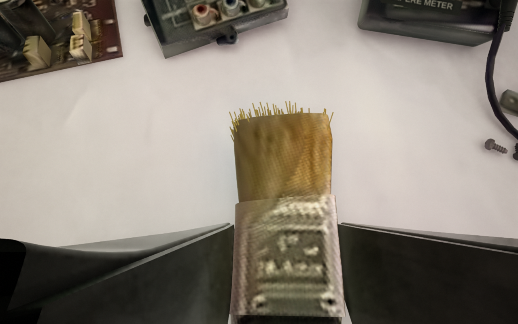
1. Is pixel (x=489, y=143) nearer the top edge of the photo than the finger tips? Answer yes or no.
Yes
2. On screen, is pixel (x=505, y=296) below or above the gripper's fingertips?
Below
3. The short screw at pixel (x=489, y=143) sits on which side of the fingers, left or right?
Right
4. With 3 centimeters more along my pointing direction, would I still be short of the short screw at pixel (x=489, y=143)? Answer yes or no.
Yes
